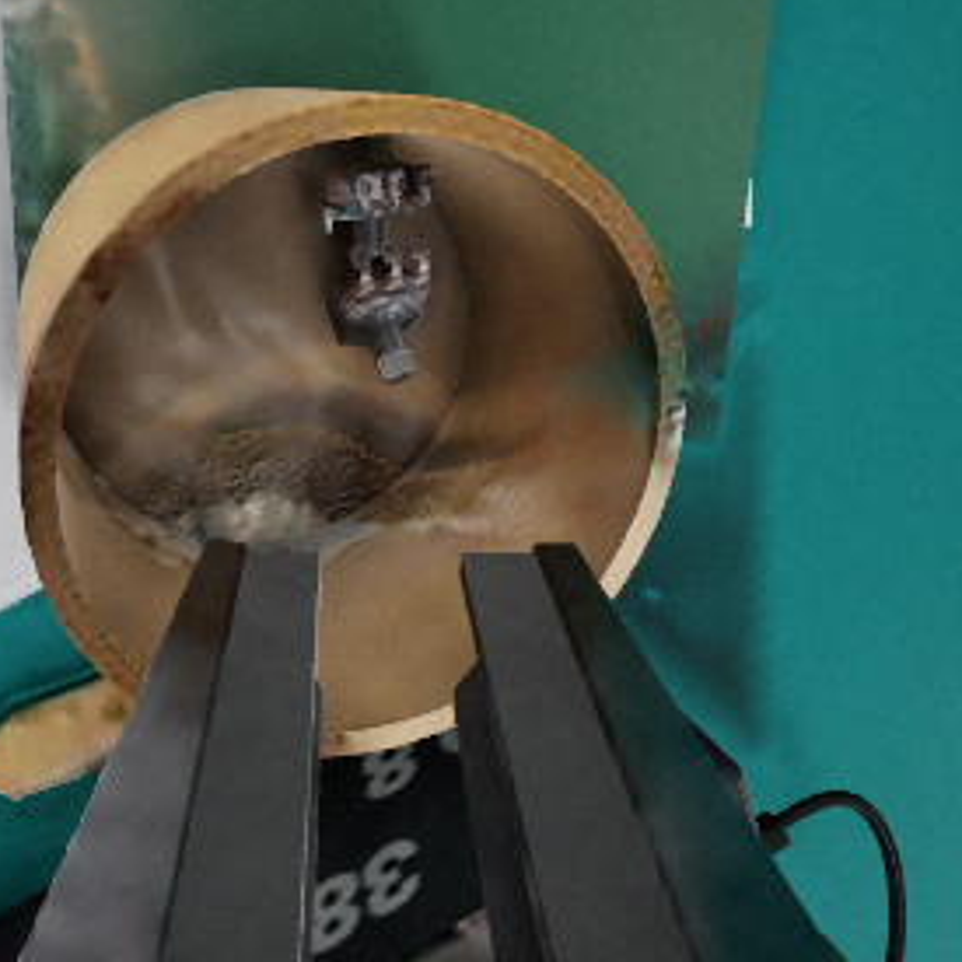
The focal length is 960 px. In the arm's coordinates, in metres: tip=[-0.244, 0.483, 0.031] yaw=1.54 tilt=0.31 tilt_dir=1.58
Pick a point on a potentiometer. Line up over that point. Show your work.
Potentiometer: at (365, 194)
Where the gripper would land: (232, 402)
Error right in the image: about 0.018 m
Error up in the image: about 0.039 m
Image right, in the arm's axes = (cos(yaw), sin(yaw)) = (cos(1.54), sin(1.54)) = (0.031, 1.000)
Image up, in the arm's axes = (-sin(yaw), cos(yaw)) = (-1.000, 0.031)
Move = error right * image right + error up * image up = 0.018 * (0.031, 1.000) + 0.039 * (-1.000, 0.031) = (-0.038, 0.019) m
New position = tip + move = (-0.244, 0.483) + (-0.038, 0.019) = (-0.282, 0.502) m
Length of the move = sqrt((-0.038)^2 + 0.019^2) = 0.042 m
Lined up before moving (within 0.02 m)? 0.042 >= 0.02, so no
